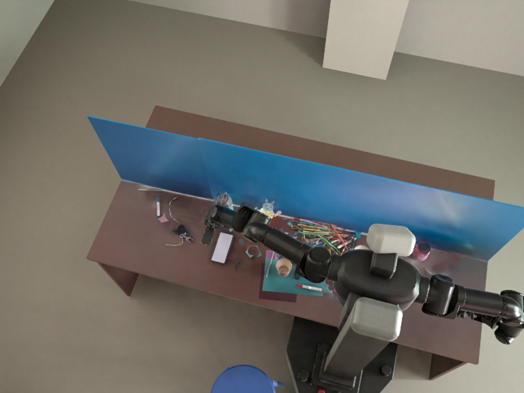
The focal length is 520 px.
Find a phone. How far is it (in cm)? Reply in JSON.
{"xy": [220, 256], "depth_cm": 257.4}
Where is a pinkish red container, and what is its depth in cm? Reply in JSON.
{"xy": [421, 253], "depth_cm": 248.4}
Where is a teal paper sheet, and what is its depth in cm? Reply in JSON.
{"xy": [274, 286], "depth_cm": 251.0}
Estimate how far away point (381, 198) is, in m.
2.262
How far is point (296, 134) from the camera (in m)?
3.781
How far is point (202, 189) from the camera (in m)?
2.645
